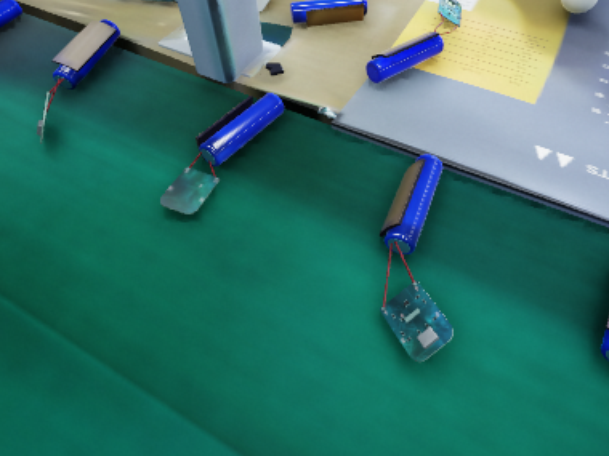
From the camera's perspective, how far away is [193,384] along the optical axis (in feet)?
0.737

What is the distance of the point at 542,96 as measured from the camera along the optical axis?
0.313m

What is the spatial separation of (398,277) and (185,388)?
0.396 ft

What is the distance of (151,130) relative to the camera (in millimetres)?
323

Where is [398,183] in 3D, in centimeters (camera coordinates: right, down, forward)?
(6.2, -3.0, 28.5)

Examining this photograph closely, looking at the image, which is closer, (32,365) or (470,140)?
(32,365)

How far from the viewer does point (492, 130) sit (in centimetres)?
29.6

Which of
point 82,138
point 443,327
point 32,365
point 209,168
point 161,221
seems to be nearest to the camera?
point 443,327

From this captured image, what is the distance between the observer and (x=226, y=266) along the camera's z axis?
0.848ft

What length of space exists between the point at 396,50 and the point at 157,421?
27.5cm

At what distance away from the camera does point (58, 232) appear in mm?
277

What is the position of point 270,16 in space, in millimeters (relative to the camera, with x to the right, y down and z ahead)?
(-31, -194, 389)

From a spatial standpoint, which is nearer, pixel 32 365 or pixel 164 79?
pixel 32 365

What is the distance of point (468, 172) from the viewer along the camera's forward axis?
0.278 meters

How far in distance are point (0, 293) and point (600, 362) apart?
313mm

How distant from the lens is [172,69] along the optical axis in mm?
363

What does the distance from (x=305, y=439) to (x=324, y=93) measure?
22.8 centimetres
